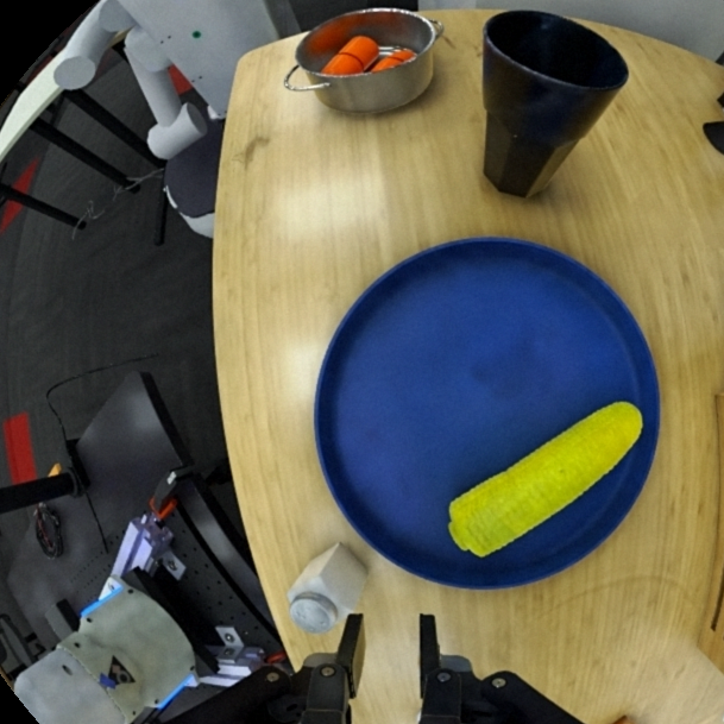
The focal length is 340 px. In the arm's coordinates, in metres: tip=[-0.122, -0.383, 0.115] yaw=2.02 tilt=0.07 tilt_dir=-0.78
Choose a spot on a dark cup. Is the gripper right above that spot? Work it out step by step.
Dark cup: pixel (529, 142)
Going straight down, the gripper lands at: (408, 540)
Gap right in the picture ≈ 0.076 m
Gap up in the picture ≈ 0.255 m
Picture right, in the arm's axes = (cos(yaw), sin(yaw)) = (cos(2.02), sin(2.02)) = (-0.434, 0.901)
Picture up, in the arm's axes = (-sin(yaw), cos(yaw)) = (-0.901, -0.434)
Move = gap right · picture right + gap up · picture up = 0.076 · (-0.434, 0.901) + 0.255 · (-0.901, -0.434) = (-0.263, -0.042) m
Goal = tip + move = (-0.122, -0.383) + (-0.263, -0.042) = (-0.385, -0.425) m
Length of the move = √((-0.263)² + (-0.042)²) = 0.266 m
Lined up (within 0.02 m)? 0.266 ≥ 0.02, so no
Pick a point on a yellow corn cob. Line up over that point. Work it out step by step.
Yellow corn cob: pixel (575, 459)
Going straight down, the gripper lands at: (408, 540)
Gap right in the picture ≈ 0.104 m
Gap up in the picture ≈ 0.069 m
Picture right, in the arm's axes = (cos(yaw), sin(yaw)) = (cos(2.02), sin(2.02)) = (-0.434, 0.901)
Picture up, in the arm's axes = (-sin(yaw), cos(yaw)) = (-0.901, -0.434)
Move = gap right · picture right + gap up · picture up = 0.104 · (-0.434, 0.901) + 0.069 · (-0.901, -0.434) = (-0.107, 0.064) m
Goal = tip + move = (-0.122, -0.383) + (-0.107, 0.064) = (-0.229, -0.319) m
Length of the move = √((-0.107)² + 0.064²) = 0.125 m
Lined up to begin with (within 0.02 m)? 0.125 ≥ 0.02, so no
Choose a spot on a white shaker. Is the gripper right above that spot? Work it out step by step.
White shaker: pixel (338, 567)
Going straight down, the gripper lands at: (408, 540)
Gap right in the picture ≈ -0.047 m
Gap up in the picture ≈ -0.012 m
Picture right, in the arm's axes = (cos(yaw), sin(yaw)) = (cos(2.02), sin(2.02)) = (-0.434, 0.901)
Picture up, in the arm's axes = (-sin(yaw), cos(yaw)) = (-0.901, -0.434)
Move = gap right · picture right + gap up · picture up = -0.047 · (-0.434, 0.901) + (-0.012) · (-0.901, -0.434) = (0.031, -0.037) m
Goal = tip + move = (-0.122, -0.383) + (0.031, -0.037) = (-0.091, -0.420) m
Length of the move = √(0.031² + (-0.037)²) = 0.048 m
Lined up (within 0.02 m)? 0.048 ≥ 0.02, so no
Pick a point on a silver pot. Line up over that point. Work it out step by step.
Silver pot: pixel (398, 92)
Going straight down, the gripper lands at: (408, 540)
Gap right in the picture ≈ -0.007 m
Gap up in the picture ≈ 0.357 m
Picture right, in the arm's axes = (cos(yaw), sin(yaw)) = (cos(2.02), sin(2.02)) = (-0.434, 0.901)
Picture up, in the arm's axes = (-sin(yaw), cos(yaw)) = (-0.901, -0.434)
Move = gap right · picture right + gap up · picture up = -0.007 · (-0.434, 0.901) + 0.357 · (-0.901, -0.434) = (-0.319, -0.161) m
Goal = tip + move = (-0.122, -0.383) + (-0.319, -0.161) = (-0.441, -0.544) m
Length of the move = √((-0.319)² + (-0.161)²) = 0.357 m
Lined up to begin with (within 0.02 m)? 0.357 ≥ 0.02, so no
